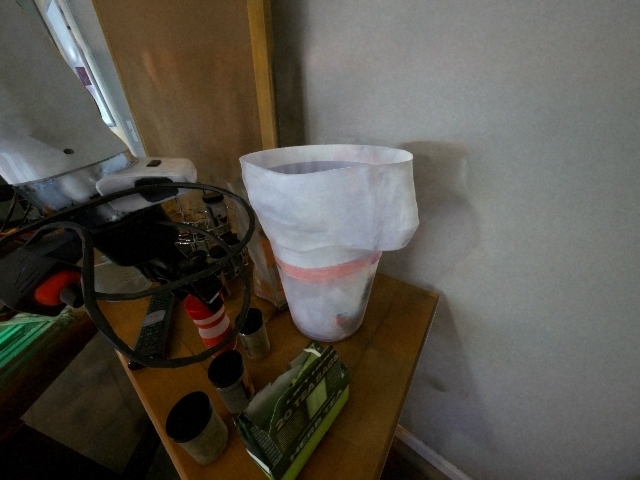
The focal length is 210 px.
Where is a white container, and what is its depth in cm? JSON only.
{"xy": [359, 203], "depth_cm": 22.3}
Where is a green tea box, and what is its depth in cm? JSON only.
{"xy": [295, 420], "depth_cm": 20.8}
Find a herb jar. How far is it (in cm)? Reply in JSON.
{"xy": [206, 444], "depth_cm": 24.6}
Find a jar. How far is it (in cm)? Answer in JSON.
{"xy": [234, 402], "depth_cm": 29.4}
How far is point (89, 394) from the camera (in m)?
1.143
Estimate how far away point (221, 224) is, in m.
0.490
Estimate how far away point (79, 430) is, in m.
1.008
